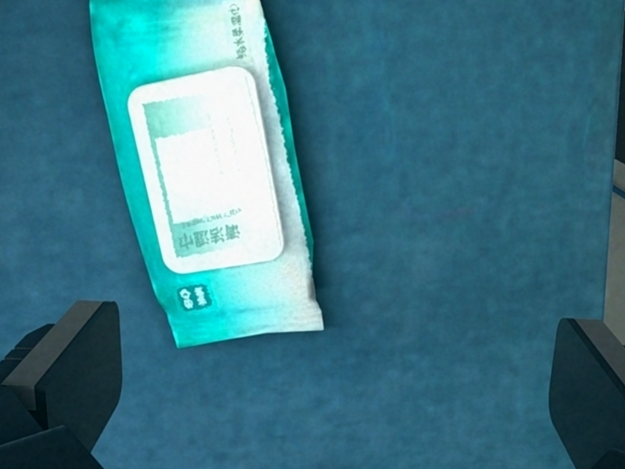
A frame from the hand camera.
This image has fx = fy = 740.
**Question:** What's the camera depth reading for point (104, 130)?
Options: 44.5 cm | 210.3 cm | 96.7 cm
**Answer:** 44.5 cm

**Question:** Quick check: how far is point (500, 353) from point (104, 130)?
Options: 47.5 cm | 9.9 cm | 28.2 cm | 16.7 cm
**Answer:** 28.2 cm

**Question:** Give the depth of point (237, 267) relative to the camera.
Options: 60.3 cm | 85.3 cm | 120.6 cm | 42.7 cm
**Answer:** 42.7 cm

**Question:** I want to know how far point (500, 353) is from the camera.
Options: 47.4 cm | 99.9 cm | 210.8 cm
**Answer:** 47.4 cm

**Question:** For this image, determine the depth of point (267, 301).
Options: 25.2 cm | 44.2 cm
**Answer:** 44.2 cm

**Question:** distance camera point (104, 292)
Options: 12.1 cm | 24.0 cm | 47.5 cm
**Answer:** 47.5 cm

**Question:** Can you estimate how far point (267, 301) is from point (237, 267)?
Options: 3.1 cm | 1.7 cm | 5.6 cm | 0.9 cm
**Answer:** 3.1 cm

